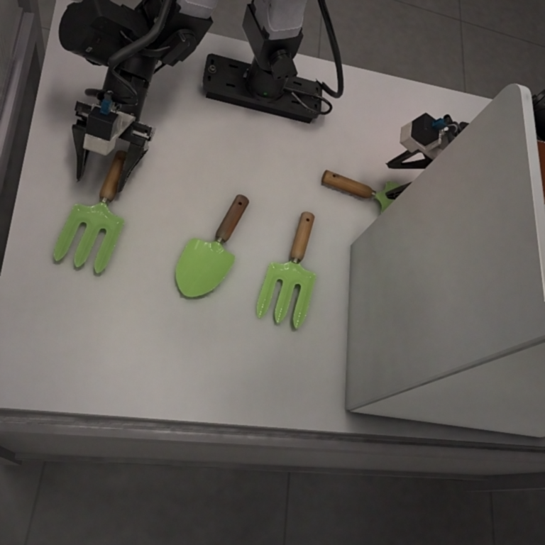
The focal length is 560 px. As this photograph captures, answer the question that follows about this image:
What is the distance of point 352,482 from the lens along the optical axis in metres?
1.492

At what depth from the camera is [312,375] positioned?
2.577ft

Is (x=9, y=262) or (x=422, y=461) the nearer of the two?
(x=9, y=262)

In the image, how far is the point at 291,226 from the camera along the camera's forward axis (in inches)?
34.05

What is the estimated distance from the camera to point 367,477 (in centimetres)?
150.7

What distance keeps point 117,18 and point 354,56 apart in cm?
157.3

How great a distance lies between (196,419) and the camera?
72.2 cm

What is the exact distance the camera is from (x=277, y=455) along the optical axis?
1051mm

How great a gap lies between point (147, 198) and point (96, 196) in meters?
0.071

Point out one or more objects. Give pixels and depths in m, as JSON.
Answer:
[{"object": "green hand fork", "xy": [93, 221], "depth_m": 0.772}]

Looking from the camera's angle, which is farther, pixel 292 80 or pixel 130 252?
pixel 292 80

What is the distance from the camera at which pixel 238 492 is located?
1.406 meters

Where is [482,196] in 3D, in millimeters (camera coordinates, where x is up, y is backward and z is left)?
(74, -543, -205)

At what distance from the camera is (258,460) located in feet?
3.899

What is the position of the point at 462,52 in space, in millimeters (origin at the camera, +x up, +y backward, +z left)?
(885, -2239, -762)

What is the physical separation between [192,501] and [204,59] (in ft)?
3.344

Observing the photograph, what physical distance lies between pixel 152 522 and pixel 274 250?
0.847 metres

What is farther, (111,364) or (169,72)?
(169,72)
